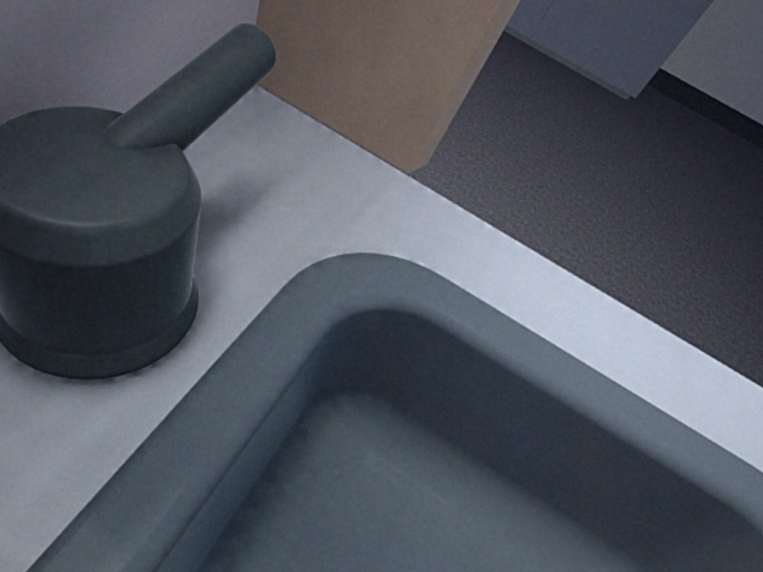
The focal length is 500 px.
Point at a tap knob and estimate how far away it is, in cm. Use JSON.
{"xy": [77, 264], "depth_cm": 8.0}
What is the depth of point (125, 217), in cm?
8.2
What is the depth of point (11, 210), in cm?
7.6
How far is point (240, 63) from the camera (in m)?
0.106
